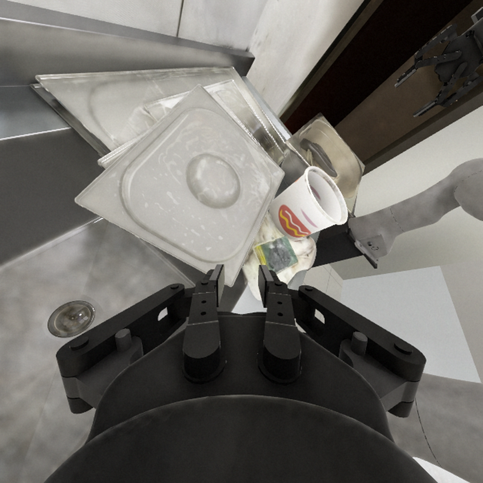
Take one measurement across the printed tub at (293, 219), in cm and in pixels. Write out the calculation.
Actual size ≈ 13.0 cm
Edge pixels: (288, 187), (326, 227)
Size in pixels = √((326 − 288)² + (227 − 187)²) = 55 px
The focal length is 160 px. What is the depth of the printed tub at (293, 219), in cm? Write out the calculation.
Distance from the camera = focal length × actual size ÷ size in pixels = 160 × 13.0 ÷ 55 = 37.8 cm
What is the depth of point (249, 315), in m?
0.081
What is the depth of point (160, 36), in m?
0.329
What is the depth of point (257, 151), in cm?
38.6
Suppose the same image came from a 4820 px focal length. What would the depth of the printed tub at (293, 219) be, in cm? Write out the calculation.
Distance from the camera = focal length × actual size ÷ size in pixels = 4820 × 13.0 ÷ 55 = 1139.3 cm
